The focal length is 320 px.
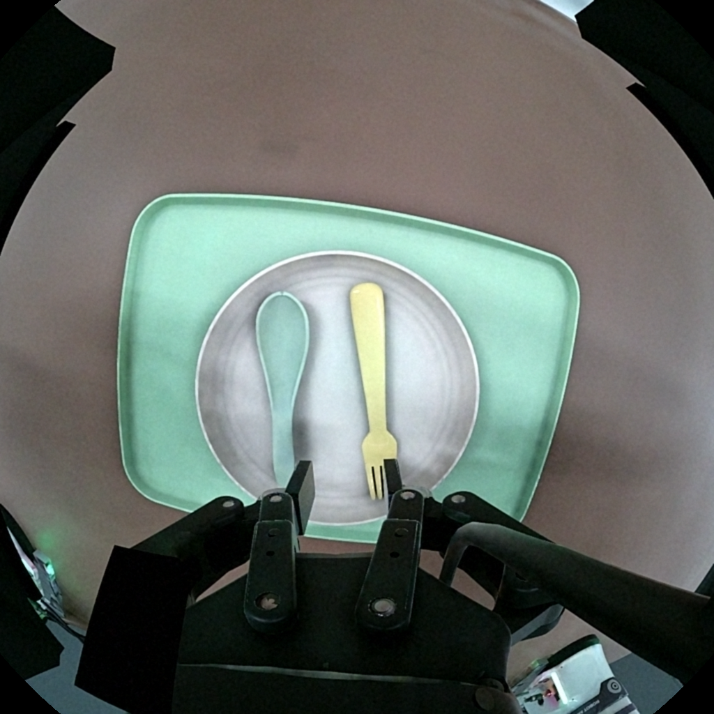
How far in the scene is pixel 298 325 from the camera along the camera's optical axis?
0.215 metres

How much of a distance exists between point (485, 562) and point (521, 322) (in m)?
0.201

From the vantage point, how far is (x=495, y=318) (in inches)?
9.21

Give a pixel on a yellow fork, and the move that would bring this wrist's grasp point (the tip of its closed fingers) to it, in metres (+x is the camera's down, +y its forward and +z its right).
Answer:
(366, 323), offset (-0.084, 0.056, 0.010)

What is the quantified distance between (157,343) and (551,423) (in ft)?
1.115

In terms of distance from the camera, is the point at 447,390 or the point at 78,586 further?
the point at 78,586

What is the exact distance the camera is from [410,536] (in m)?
0.080

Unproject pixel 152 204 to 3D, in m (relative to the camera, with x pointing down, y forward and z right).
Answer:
(-0.122, 0.199, -0.163)

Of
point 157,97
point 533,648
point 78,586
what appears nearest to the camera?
point 157,97

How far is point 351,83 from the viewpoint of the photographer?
20.6 cm

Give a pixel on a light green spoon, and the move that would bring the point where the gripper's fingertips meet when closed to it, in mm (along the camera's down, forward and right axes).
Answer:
(292, 335), offset (-77, 62, -41)

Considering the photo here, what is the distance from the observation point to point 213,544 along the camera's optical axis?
100mm

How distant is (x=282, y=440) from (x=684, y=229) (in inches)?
20.83

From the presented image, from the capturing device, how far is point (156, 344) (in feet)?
0.735

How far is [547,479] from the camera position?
0.262 meters

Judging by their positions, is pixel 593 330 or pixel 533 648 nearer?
pixel 593 330

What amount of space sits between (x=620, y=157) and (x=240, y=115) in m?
0.395

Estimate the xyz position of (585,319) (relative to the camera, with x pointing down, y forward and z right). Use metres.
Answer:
(-0.035, 0.243, 0.211)

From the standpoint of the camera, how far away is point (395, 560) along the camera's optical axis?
7.0 centimetres
